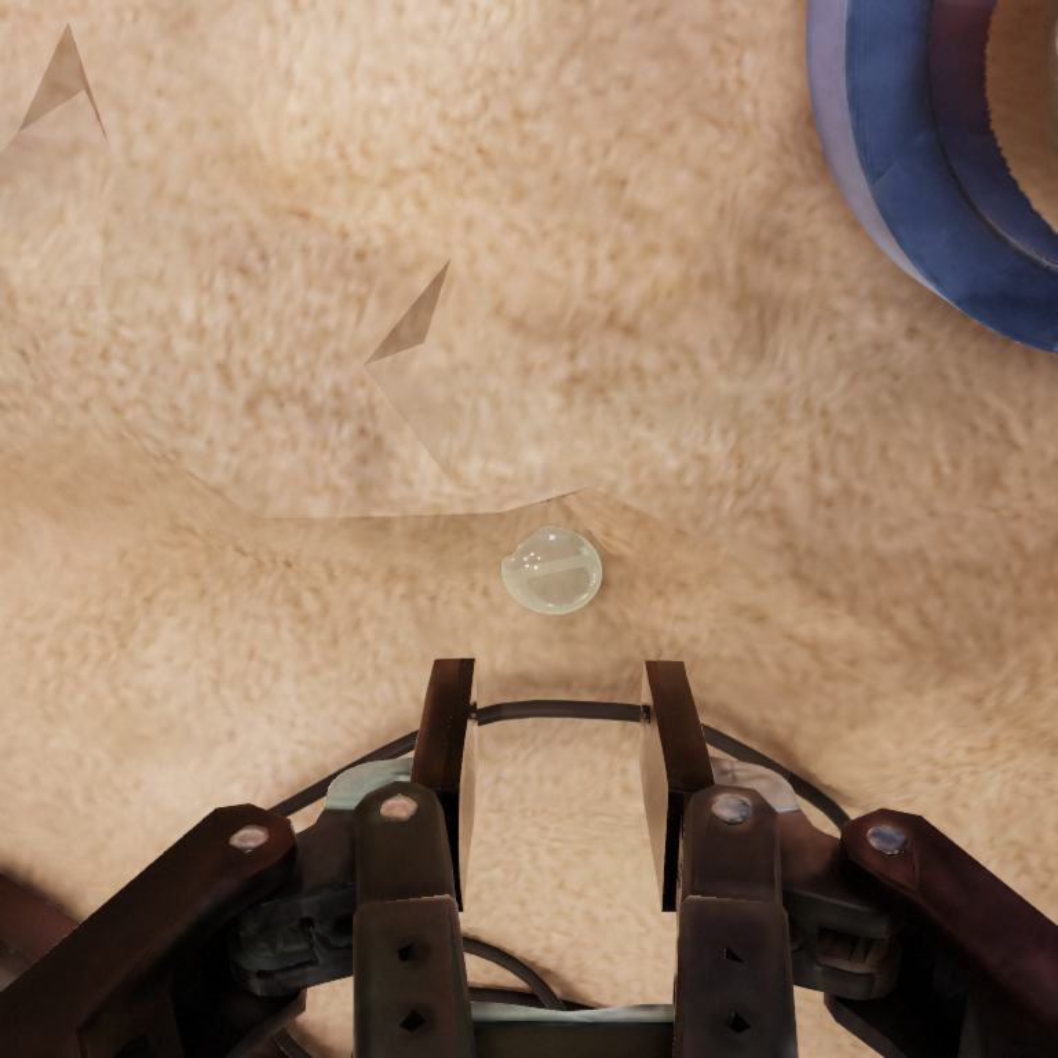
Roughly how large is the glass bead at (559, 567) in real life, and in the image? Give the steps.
Physical size ≈ 1.8 cm
Edges: (520, 603), (588, 542)
Size in pixels = √((588 − 520)² + (603 − 542)²) = 91 px
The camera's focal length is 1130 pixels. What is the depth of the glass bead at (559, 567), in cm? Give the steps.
Distance from the camera = focal length × physical size ÷ size in pixels = 1130 × 1.8 ÷ 91 = 22.4 cm
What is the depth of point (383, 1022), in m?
0.11
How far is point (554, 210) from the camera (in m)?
0.20
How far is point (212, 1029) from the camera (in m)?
0.14
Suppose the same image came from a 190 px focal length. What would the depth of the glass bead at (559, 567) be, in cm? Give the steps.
Distance from the camera = focal length × physical size ÷ size in pixels = 190 × 1.8 ÷ 91 = 3.8 cm
